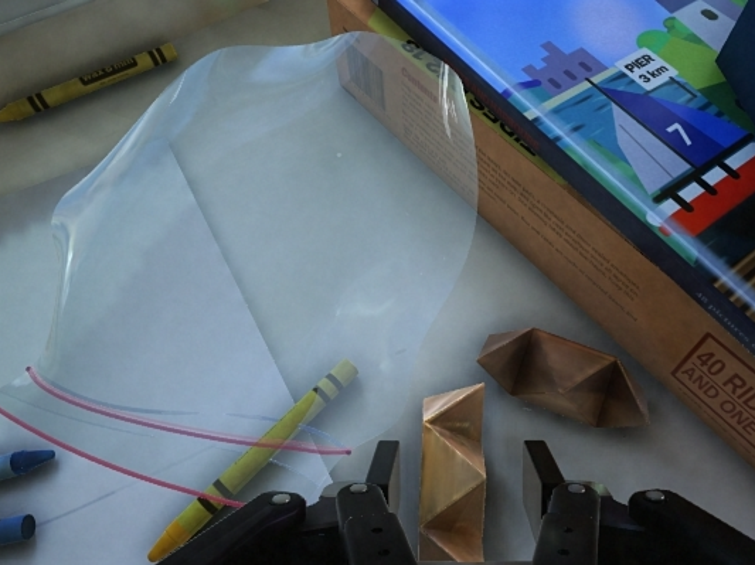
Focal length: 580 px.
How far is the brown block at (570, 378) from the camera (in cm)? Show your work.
True size ≈ 6.1 cm
Edges: (483, 346), (647, 407)
Size in the image = √((647 - 483)² + (407 - 346)²) = 175 px
Distance from the camera = focal length × true size / size in the image = 580 × 6.1 / 175 = 20.2 cm
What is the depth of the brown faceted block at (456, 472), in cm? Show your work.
True size ≈ 2.1 cm
Edges: (420, 471), (485, 473)
Size in the image = √((485 - 420)² + (473 - 471)²) = 65 px
Distance from the camera = focal length × true size / size in the image = 580 × 2.1 / 65 = 18.7 cm
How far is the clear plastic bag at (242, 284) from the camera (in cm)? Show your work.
True size ≈ 15.2 cm
Edges: (173, 489), (327, 38)
Size in the image = √((327 - 173)² + (489 - 38)²) = 477 px
Distance from the camera = focal length × true size / size in the image = 580 × 15.2 / 477 = 18.5 cm
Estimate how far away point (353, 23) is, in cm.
25.5
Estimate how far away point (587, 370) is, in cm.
20.8
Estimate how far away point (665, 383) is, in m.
0.226
